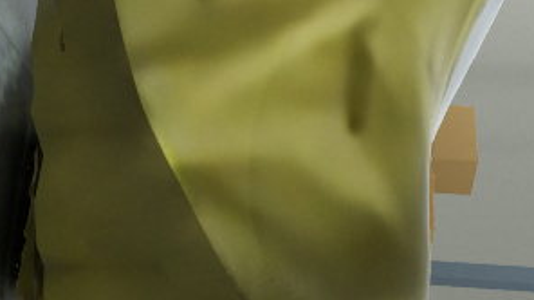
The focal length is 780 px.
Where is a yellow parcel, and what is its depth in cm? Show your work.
Pixel: (289, 22)
Edges: (32, 94), (429, 193)
Size in pixels = sqrt((429 - 32)**2 + (193 - 94)**2) = 409 px
Actual size ~ 8.8 cm
Depth = focal length * actual size / size in pixels = 780 * 8.8 / 409 = 16.8 cm
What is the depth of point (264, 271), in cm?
12.3
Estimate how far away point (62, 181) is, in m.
0.137
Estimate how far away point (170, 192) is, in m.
0.125
